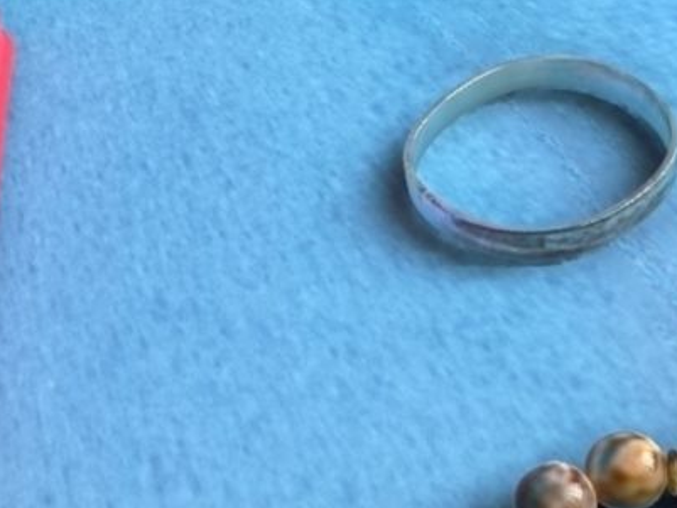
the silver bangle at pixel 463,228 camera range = 192 mm
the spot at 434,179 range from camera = 212 mm
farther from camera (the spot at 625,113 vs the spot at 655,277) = The spot at 625,113
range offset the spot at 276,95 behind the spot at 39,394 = 52 mm
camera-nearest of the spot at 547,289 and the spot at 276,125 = The spot at 547,289
